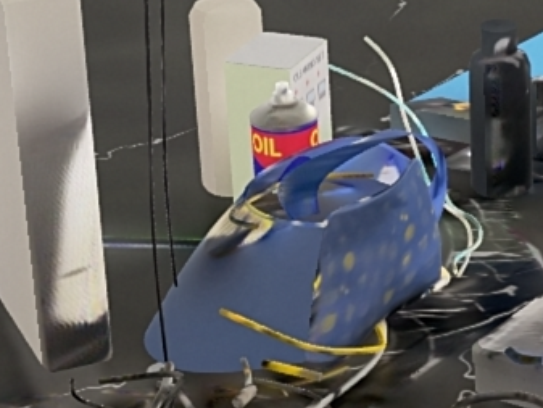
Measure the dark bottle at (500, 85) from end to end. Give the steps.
True span ≈ 18.5 cm
Endpoints: (500, 19), (500, 197)
Span in pixels = 197 - 19 = 178 px
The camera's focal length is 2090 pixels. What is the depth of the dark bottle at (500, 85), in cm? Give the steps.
Depth = focal length · true span / span in pixels = 2090 · 18.5 / 178 = 217.2 cm
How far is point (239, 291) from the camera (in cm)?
181.5
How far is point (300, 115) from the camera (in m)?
1.936
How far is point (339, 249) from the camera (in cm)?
181.3
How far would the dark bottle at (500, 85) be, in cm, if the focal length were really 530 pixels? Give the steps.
Depth = focal length · true span / span in pixels = 530 · 18.5 / 178 = 55.1 cm
